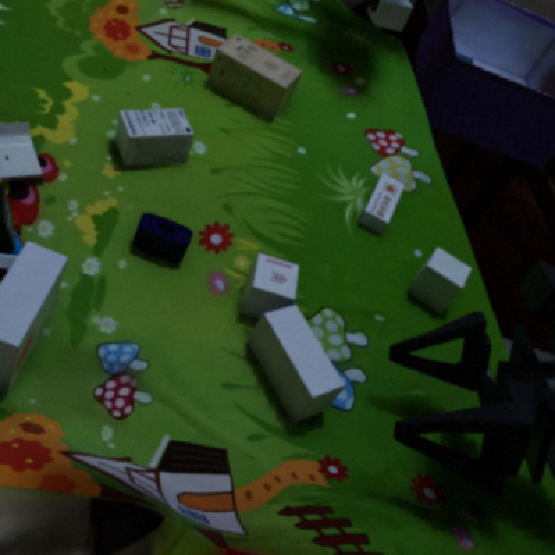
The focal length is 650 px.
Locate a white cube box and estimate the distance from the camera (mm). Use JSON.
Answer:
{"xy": [398, 3], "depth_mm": 809}

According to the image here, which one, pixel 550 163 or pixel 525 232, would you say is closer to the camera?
pixel 525 232

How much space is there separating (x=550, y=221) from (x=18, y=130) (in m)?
1.38

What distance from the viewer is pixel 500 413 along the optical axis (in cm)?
43.3

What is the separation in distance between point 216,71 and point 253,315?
34.4cm

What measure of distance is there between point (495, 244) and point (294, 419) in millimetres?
1421

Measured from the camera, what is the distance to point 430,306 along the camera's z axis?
0.67m

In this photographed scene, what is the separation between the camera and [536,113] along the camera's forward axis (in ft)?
3.54

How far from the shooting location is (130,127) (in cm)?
63.2

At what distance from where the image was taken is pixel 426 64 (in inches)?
46.29

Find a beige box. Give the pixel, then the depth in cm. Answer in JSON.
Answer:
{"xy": [246, 74], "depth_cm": 75.8}

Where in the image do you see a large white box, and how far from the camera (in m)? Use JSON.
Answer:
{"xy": [0, 345], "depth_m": 0.420}

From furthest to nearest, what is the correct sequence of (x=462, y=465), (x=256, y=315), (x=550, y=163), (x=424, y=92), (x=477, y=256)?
1. (x=550, y=163)
2. (x=477, y=256)
3. (x=424, y=92)
4. (x=256, y=315)
5. (x=462, y=465)

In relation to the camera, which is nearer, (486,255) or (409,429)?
(409,429)

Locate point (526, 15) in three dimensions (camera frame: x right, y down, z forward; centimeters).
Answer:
(48.2, -50.6, 127.4)

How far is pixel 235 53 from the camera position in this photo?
0.76 meters

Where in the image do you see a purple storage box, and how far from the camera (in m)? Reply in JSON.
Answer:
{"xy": [470, 102], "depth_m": 1.081}

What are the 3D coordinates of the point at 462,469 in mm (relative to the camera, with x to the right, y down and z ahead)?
(126, 131, 456)

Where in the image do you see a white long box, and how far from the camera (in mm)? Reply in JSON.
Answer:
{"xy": [309, 384], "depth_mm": 507}

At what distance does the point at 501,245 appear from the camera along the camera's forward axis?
1.81 meters

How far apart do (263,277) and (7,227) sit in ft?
0.69

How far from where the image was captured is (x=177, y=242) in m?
0.58
